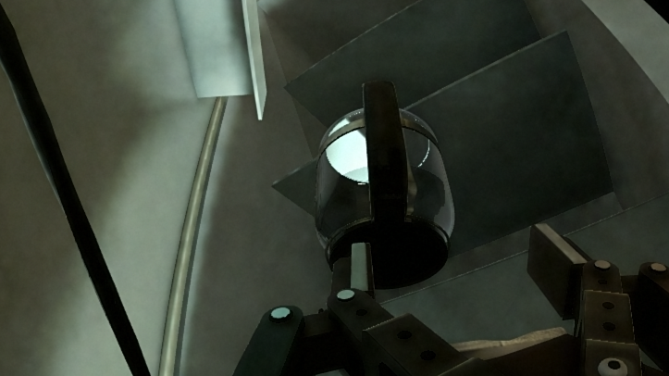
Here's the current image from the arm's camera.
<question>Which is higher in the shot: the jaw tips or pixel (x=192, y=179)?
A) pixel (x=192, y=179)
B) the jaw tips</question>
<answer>A</answer>
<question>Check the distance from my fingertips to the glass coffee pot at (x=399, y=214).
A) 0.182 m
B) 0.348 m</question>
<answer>A</answer>
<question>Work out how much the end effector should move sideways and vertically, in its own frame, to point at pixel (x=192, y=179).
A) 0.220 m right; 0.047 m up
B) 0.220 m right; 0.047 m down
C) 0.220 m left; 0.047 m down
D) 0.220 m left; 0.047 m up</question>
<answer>C</answer>
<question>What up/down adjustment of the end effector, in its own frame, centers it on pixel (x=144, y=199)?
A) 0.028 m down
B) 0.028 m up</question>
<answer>A</answer>
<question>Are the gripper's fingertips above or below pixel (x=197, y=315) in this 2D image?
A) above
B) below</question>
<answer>A</answer>
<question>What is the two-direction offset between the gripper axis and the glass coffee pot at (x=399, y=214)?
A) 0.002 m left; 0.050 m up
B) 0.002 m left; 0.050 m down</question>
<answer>B</answer>
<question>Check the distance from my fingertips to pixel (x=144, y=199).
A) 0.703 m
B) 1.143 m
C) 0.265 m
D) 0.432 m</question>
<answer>C</answer>
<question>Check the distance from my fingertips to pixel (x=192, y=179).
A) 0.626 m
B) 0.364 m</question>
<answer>B</answer>
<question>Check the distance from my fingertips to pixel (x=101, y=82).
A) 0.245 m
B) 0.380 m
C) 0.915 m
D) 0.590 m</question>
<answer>A</answer>
